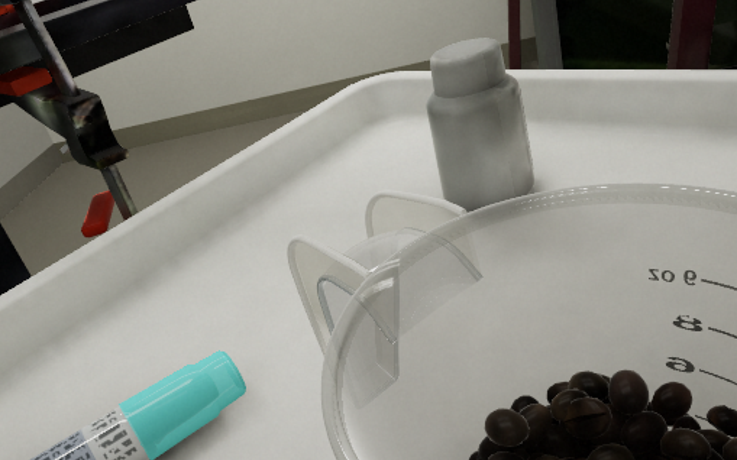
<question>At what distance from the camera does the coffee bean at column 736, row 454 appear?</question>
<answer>Depth: 110 millimeters.</answer>
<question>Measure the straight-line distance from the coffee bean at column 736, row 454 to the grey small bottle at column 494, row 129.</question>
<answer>approx 189 millimeters</answer>
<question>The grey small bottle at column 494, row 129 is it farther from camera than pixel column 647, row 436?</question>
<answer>Yes.</answer>
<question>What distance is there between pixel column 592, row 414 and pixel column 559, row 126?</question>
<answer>Close to 257 millimeters.</answer>
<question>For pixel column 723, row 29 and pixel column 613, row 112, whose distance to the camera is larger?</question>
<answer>Looks like pixel column 723, row 29.</answer>
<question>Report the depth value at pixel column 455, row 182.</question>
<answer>It's roughly 299 millimeters from the lens.</answer>
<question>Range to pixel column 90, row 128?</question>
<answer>Somewhere near 402 millimeters.</answer>
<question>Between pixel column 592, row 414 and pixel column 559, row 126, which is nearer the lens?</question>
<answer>pixel column 592, row 414</answer>
